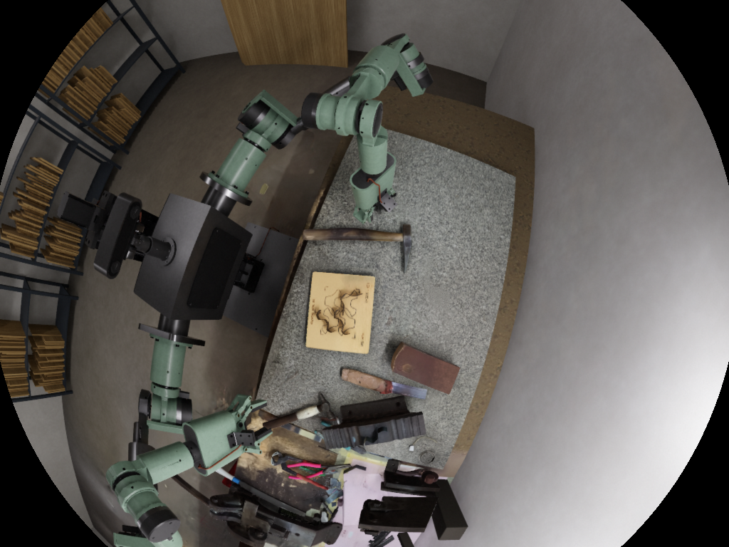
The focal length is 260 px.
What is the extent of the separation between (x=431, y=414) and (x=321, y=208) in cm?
66.1

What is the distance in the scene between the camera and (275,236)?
1303mm

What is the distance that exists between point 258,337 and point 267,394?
41.16 inches

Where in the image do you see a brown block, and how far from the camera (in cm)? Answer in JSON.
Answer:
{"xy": [410, 361], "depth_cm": 58.8}

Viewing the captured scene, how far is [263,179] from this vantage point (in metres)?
1.775

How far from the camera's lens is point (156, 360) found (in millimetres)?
477

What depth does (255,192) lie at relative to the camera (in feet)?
5.779

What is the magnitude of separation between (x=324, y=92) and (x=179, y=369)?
2.569ft

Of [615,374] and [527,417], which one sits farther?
[527,417]

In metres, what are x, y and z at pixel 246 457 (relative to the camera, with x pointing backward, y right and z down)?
(-0.641, -0.390, 0.609)

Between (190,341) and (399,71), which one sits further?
(190,341)

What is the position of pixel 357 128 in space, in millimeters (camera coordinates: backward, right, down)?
(-310, -9, -194)

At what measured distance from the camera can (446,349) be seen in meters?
0.651

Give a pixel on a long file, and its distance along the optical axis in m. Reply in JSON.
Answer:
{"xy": [235, 479], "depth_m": 0.608}

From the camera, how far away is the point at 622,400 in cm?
21.9

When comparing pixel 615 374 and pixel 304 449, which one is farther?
pixel 304 449

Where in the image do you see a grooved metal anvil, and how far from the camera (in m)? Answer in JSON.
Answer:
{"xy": [363, 418], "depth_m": 0.612}

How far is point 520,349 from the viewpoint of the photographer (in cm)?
60.3

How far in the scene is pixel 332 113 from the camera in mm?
294

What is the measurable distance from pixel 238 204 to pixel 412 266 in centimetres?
160.7

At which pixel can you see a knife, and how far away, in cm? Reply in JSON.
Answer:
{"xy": [362, 378], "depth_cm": 63.1}

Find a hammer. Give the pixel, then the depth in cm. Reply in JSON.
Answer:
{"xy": [392, 237], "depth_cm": 68.0}
